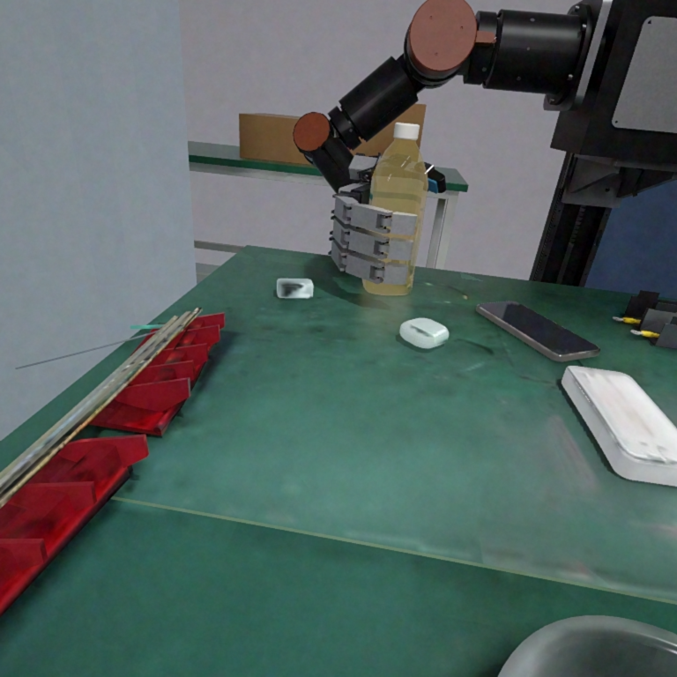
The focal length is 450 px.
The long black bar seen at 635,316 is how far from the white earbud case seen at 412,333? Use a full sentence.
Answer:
From the white earbud case seen at 412,333 to the long black bar seen at 635,316 it is 39.2 cm.
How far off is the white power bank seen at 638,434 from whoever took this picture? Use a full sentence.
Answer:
The distance from the camera to the white power bank seen at 638,434 is 38.0 cm.
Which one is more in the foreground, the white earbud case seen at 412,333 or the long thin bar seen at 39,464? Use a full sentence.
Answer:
In the comparison between the white earbud case seen at 412,333 and the long thin bar seen at 39,464, the closer to the camera is the long thin bar.
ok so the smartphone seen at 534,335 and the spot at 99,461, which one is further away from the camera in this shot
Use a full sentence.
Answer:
Comparing how far the smartphone seen at 534,335 and the spot at 99,461 are from the camera, the farther is the smartphone seen at 534,335.
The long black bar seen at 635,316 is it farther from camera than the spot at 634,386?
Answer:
Yes.
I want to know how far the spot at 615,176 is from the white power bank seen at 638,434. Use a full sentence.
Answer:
The spot at 615,176 and the white power bank seen at 638,434 are 95.3 cm apart.
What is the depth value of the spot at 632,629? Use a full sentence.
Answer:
The spot at 632,629 appears at a camera distance of 20.6 cm.
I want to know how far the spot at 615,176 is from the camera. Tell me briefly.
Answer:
The depth of the spot at 615,176 is 109.3 cm.
